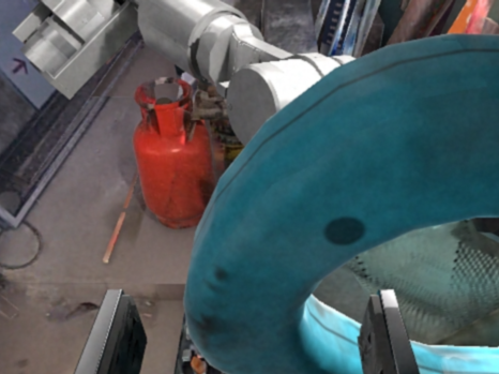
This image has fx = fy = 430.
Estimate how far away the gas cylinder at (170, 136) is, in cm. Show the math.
True span ≈ 60.0 cm
Edge pixels: (158, 78), (189, 228)
Span in pixels = √((189 − 158)² + (228 − 78)²) = 153 px
Depth = focal length × true span ÷ span in pixels = 430 × 60.0 ÷ 153 = 168.6 cm
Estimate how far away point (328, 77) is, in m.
0.09
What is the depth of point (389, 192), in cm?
8.3
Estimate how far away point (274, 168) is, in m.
0.09
